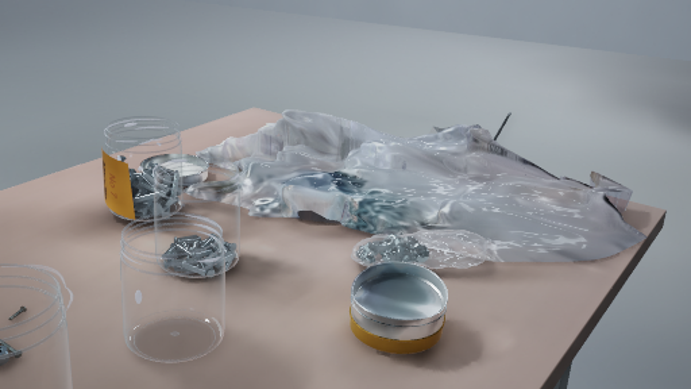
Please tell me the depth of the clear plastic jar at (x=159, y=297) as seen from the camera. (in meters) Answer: 0.609m.
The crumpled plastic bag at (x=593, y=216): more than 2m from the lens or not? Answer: No.
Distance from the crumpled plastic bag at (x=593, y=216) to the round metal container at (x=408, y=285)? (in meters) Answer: 0.307m.
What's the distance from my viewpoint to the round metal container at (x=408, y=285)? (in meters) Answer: 0.715m.
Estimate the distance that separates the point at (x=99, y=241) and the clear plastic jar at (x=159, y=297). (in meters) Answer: 0.251m.
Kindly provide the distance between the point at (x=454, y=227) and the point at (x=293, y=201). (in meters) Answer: 0.181m.
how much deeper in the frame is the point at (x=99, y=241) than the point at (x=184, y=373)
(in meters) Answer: 0.203m.
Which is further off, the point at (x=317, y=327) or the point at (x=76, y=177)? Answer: The point at (x=76, y=177).
